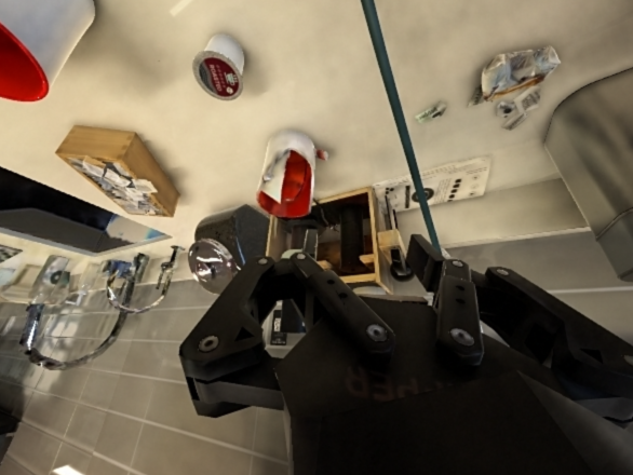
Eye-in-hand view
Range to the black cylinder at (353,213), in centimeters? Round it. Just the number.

50

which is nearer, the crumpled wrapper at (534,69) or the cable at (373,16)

cable

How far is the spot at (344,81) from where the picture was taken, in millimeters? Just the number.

279

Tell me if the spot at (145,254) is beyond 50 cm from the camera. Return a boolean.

True

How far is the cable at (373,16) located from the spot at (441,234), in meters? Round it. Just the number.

0.42

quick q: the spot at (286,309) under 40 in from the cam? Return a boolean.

True

